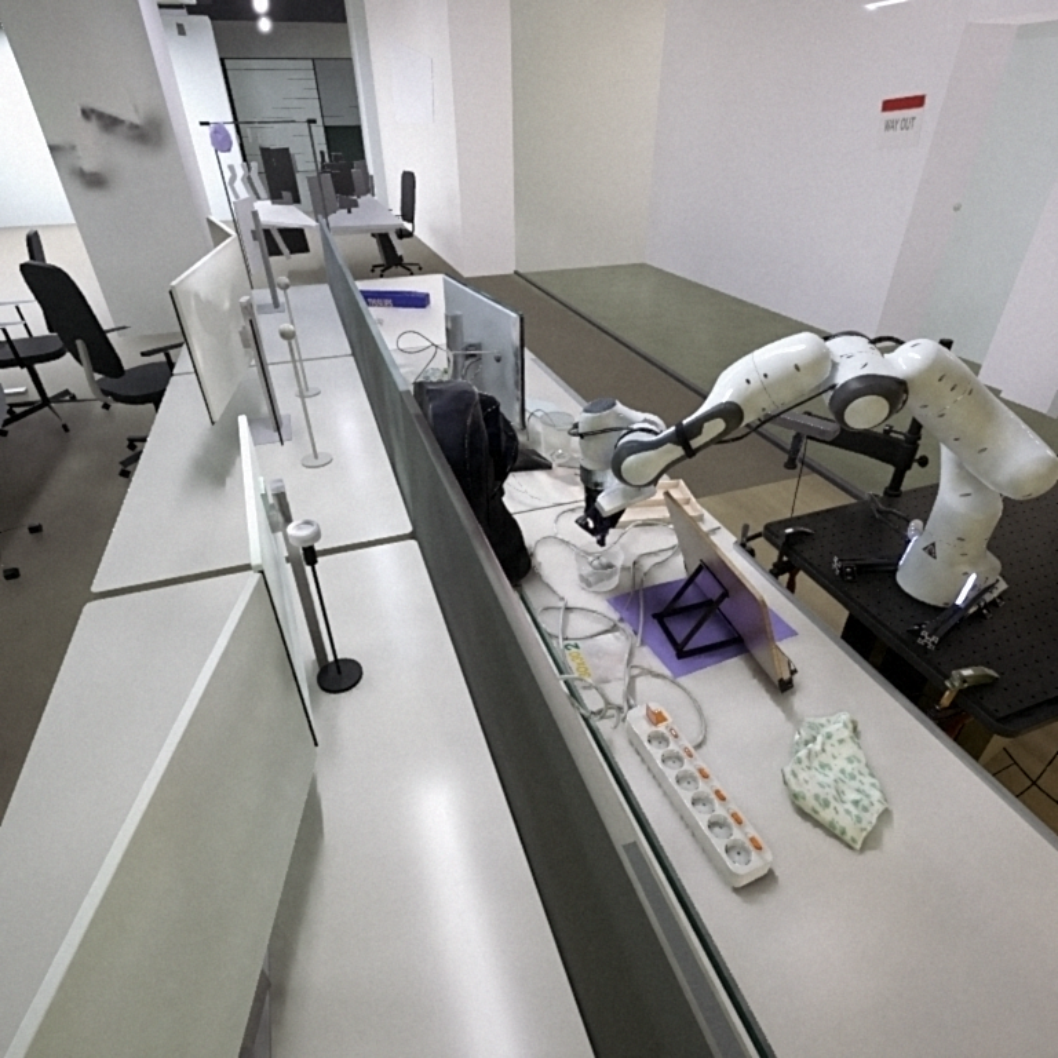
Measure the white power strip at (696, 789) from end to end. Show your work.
True size ≈ 31.3 cm
Opposite edges: (640, 706), (756, 877)
Apparent size = √((756 - 640)² + (877 - 706)²) = 207 px
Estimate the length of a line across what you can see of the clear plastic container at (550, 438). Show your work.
True size ≈ 16.0 cm
Opposite edges: (557, 412), (557, 462)
Apparent size = 462 - 412 = 50 px
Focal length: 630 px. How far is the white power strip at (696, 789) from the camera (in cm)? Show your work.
Depth = focal length × true size / apparent size = 630 × 31.3 / 207 = 95.3 cm
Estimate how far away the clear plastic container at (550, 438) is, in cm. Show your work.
Depth = focal length × true size / apparent size = 630 × 16.0 / 50 = 201.6 cm
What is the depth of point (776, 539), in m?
1.579
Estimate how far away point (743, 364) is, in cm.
112.9
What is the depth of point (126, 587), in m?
1.517
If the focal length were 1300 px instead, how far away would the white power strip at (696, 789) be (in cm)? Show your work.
Depth = focal length × true size / apparent size = 1300 × 31.3 / 207 = 196.6 cm
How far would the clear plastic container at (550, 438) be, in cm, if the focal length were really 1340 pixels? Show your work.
Depth = focal length × true size / apparent size = 1340 × 16.0 / 50 = 428.8 cm
